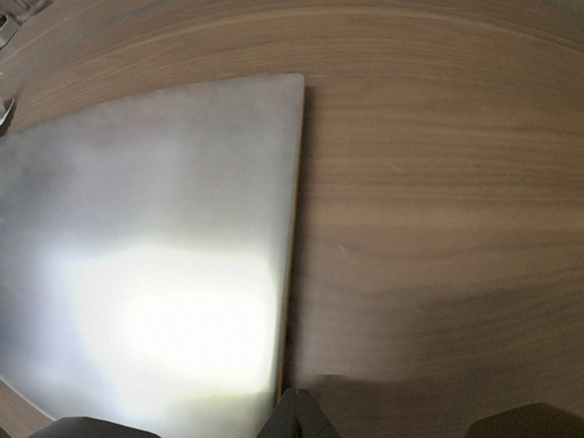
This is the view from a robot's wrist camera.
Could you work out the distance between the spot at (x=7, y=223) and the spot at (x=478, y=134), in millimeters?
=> 357
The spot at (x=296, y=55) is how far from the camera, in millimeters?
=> 187
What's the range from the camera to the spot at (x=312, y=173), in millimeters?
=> 157
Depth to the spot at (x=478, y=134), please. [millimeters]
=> 149
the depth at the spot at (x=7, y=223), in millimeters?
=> 171
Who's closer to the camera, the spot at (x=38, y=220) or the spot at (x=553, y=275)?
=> spot at (x=553, y=275)
